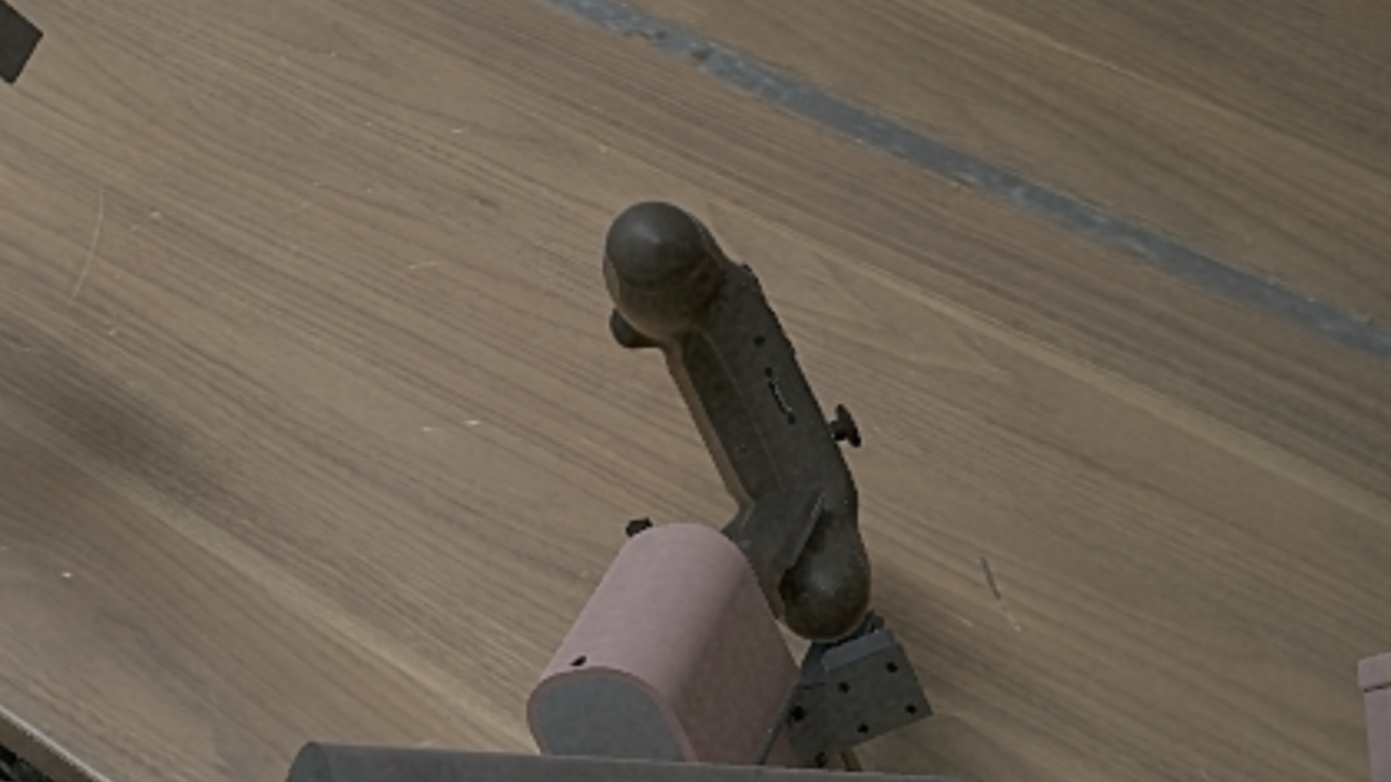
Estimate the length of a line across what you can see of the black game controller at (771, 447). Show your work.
Actual size: about 15.7 cm
Endpoints: (638, 202), (864, 618)
Apparent size = sqrt((864 - 638)^2 + (618 - 202)^2) = 473 px
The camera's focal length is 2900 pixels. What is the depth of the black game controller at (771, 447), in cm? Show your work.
Depth = focal length * actual size / apparent size = 2900 * 15.7 / 473 = 96.3 cm
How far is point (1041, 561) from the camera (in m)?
1.122
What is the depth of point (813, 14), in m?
1.354
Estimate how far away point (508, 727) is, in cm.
109.2
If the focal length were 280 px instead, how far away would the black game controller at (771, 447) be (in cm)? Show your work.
Depth = focal length * actual size / apparent size = 280 * 15.7 / 473 = 9.3 cm
